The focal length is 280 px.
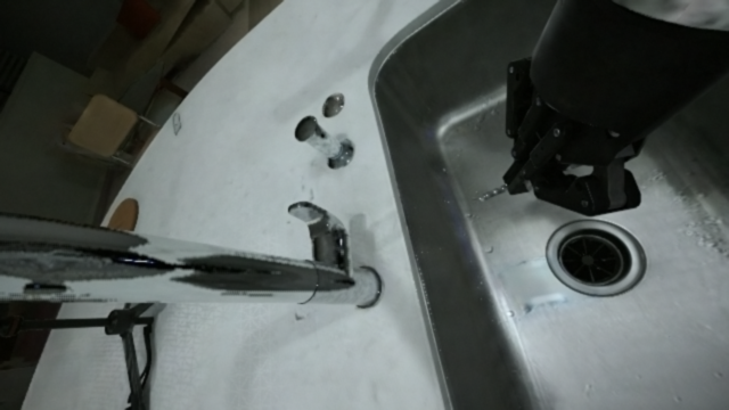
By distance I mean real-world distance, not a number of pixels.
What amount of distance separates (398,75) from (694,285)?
0.521m

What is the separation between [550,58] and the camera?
0.430ft

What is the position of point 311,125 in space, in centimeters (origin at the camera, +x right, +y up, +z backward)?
(-6.9, 10.3, -35.7)

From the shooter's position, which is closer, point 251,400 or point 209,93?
point 251,400

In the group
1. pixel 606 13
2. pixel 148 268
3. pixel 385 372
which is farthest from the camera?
pixel 385 372

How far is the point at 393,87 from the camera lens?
1.638 ft

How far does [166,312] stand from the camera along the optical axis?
0.552 m

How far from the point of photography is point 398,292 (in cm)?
31.7

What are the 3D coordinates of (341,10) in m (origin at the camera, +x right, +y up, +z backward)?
(-0.046, 0.382, -0.542)

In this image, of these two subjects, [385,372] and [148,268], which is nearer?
[148,268]

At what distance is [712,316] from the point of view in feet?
1.139

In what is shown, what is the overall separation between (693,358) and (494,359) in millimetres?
230

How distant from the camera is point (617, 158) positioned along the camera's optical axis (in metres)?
0.151

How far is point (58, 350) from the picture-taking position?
0.784 meters

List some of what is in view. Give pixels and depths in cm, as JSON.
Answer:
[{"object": "tap lever", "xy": [318, 216], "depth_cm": 28.8}, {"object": "silver flared cylinder", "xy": [313, 131], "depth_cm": 35.4}]

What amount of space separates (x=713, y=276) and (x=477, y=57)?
1.513 feet

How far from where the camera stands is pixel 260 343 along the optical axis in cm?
40.2

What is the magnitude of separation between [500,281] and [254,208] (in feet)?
1.485
